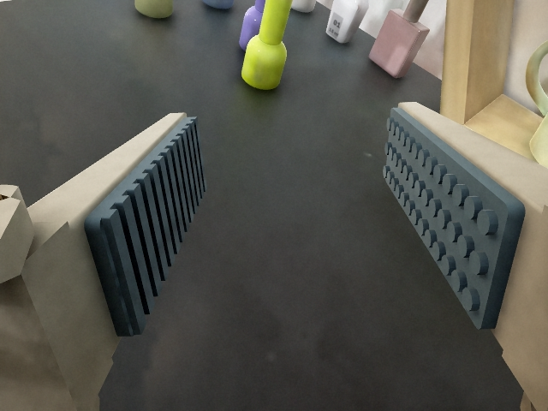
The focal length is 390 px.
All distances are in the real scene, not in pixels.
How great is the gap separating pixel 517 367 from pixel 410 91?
33.6 centimetres

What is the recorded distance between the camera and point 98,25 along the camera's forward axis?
0.29 metres

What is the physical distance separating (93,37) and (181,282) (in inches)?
8.27

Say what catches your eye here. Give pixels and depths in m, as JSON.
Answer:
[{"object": "white bottle", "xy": [350, 14], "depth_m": 0.351}, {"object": "lime bottle", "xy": [269, 62], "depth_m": 0.272}, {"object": "pink square bottle", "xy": [410, 36], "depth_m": 0.327}]

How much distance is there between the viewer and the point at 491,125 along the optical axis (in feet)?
1.00

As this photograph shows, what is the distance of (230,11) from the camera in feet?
1.19

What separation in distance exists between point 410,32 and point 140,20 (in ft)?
0.73

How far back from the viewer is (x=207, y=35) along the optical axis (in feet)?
1.06

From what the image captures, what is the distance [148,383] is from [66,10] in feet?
0.94

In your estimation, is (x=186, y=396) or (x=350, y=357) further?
(x=350, y=357)

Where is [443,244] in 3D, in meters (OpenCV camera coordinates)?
(0.028, 0.006, 0.063)

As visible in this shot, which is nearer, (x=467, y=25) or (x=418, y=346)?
(x=418, y=346)

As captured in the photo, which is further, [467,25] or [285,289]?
[467,25]

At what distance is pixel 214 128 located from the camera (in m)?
0.25

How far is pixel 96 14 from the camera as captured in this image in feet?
0.99

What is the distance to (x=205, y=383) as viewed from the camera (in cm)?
15.0

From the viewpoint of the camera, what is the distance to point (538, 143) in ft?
0.93

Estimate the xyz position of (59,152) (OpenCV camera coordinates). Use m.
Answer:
(-0.114, -0.028, 0.205)
